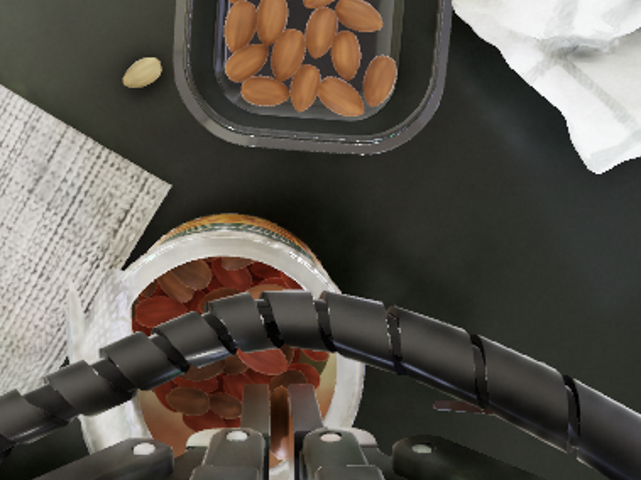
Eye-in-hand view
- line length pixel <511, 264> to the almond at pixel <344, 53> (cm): 11
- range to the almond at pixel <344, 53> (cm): 26
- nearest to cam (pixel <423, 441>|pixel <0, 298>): pixel <423, 441>
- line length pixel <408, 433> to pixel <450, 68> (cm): 15
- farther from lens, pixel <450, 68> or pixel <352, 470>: pixel <450, 68>
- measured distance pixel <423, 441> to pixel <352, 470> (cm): 3
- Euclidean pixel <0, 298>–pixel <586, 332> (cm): 23
